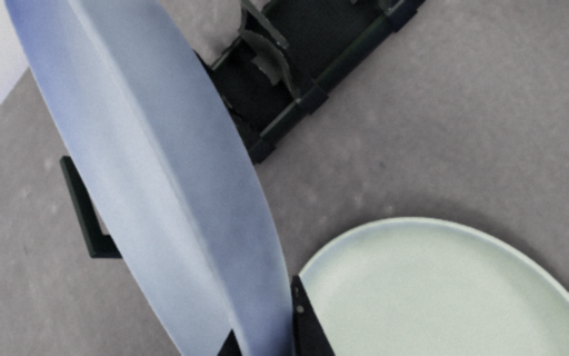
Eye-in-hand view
<question>So how far away from us is point 358,155 in this picture?</question>
<answer>28.9cm.</answer>
<question>Point 180,330 is how far from point 523,138?</question>
<answer>24.7cm.</answer>
<question>please estimate depth for point 520,183</question>
<answer>23.4cm.</answer>
<question>What's nearer the camera in this picture, point 215,198 or point 387,130?</question>
<answer>Point 215,198.</answer>
<question>Now determine: point 523,138 or point 61,80, which is farther from the camera?</question>
<answer>Point 523,138.</answer>
